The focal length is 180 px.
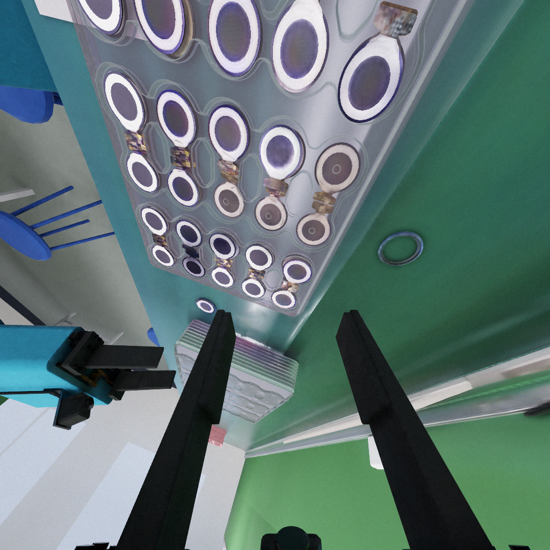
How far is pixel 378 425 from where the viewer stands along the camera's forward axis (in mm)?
67

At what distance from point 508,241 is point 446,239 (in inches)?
2.28

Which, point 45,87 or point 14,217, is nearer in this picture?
point 45,87

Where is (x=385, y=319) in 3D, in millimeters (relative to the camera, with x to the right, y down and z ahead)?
(196, 79, 320)

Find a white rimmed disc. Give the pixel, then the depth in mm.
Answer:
[282, 153], 176 mm

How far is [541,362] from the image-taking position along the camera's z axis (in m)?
0.274

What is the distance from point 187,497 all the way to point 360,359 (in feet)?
0.235

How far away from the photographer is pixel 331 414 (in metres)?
0.689

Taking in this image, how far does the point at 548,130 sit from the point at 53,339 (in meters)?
0.488

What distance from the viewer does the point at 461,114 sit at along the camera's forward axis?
0.506 ft

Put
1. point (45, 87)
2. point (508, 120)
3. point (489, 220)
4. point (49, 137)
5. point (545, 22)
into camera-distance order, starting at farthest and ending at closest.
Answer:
point (49, 137) > point (45, 87) > point (489, 220) > point (508, 120) > point (545, 22)

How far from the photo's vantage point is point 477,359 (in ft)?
1.053

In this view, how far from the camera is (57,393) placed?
196 mm

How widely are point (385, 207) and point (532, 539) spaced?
479mm

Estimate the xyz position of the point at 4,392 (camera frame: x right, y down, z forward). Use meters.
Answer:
(-0.281, 0.123, 0.187)

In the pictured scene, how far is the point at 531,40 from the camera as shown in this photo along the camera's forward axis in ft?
0.413

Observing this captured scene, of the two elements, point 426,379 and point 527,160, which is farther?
point 426,379

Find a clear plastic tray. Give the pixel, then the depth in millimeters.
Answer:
[226,199], 224 millimeters

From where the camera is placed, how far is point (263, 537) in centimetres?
7.2
